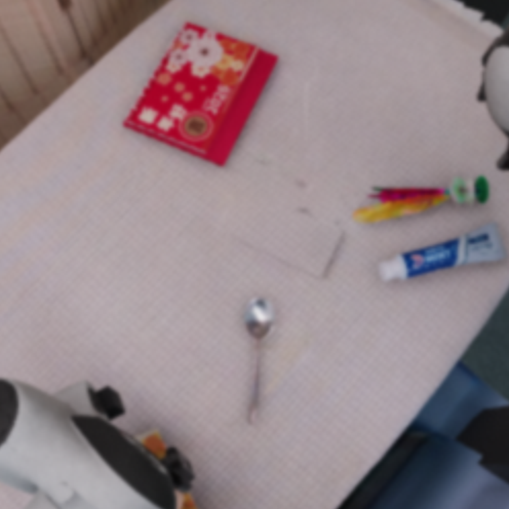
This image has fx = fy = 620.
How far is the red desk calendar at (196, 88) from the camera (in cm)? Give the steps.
Physical size ≈ 17.2 cm
Edges: (154, 67), (250, 115)
Size in pixels = sqrt((250 - 154)^2 + (115 - 67)^2) = 107 px
Distance = focal length * physical size / size in pixels = 620 * 17.2 / 107 = 99.7 cm
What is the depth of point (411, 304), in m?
0.80
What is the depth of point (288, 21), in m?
1.01
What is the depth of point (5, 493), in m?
0.72
